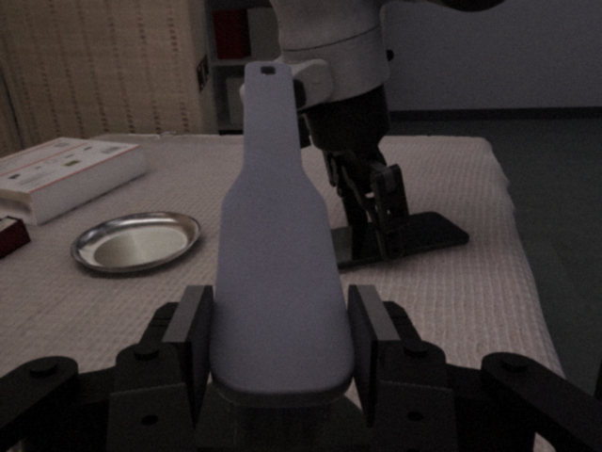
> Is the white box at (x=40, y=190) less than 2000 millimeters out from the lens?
Yes
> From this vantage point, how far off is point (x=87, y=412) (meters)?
It's 0.10 meters away.
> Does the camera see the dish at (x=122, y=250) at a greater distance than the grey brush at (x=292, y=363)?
Yes
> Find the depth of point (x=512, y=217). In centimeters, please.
Roughly 62 centimeters from the viewpoint.
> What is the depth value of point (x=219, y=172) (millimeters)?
I'd estimate 817 millimeters.
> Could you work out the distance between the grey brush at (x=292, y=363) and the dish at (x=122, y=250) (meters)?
I get 0.49 meters.
